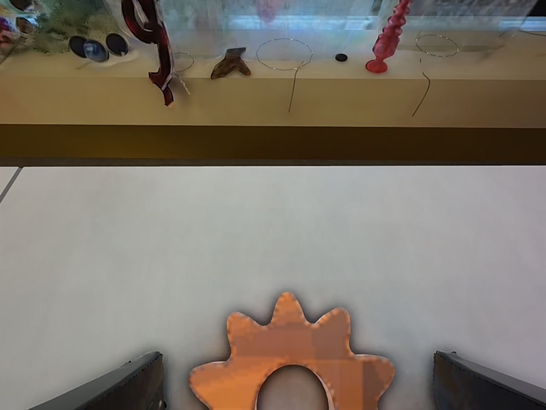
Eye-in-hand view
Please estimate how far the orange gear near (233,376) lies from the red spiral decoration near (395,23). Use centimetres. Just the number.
87.6

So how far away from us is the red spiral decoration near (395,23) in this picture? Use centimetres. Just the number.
66.6

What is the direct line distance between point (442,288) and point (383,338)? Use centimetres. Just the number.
2.8

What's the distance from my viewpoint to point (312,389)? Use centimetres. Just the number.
7.0

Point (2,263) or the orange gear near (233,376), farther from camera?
point (2,263)

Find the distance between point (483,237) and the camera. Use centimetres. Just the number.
9.2

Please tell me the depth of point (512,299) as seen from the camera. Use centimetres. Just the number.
8.2

